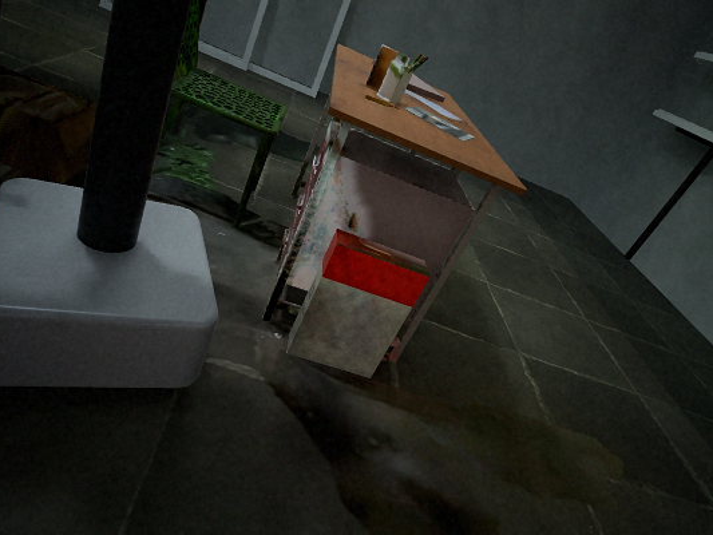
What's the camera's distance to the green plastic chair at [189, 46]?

Roughly 6.2 ft from the viewpoint.

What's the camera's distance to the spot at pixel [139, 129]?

Roughly 3.3 ft from the viewpoint.

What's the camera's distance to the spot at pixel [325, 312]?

Roughly 4.6 ft from the viewpoint.

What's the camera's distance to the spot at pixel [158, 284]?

Roughly 3.7 ft from the viewpoint.

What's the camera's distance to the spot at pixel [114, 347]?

Roughly 3.3 ft from the viewpoint.

